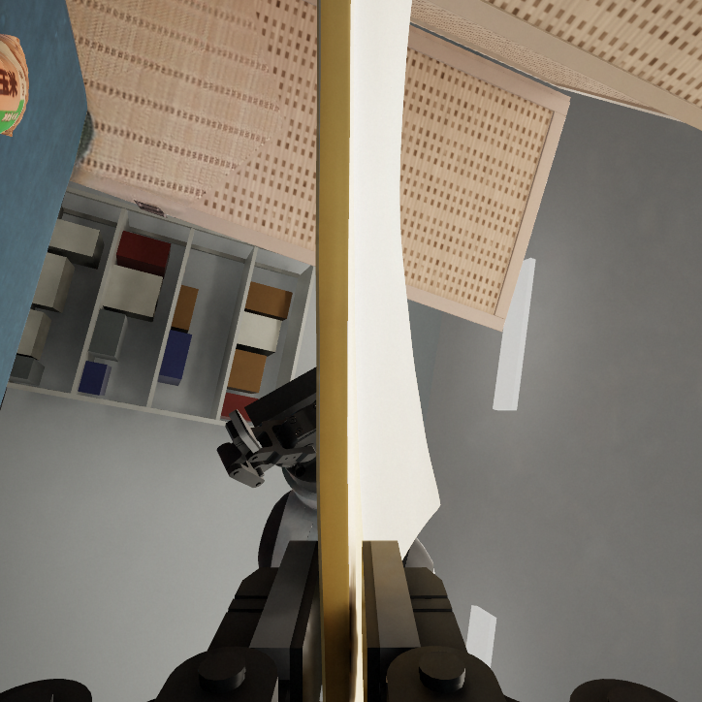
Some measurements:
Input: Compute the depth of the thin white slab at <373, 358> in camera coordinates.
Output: 0.163 m
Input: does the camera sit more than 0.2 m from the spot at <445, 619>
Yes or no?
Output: no
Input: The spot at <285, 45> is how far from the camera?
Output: 1.020 m
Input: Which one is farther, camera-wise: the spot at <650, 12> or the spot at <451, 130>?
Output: the spot at <451, 130>
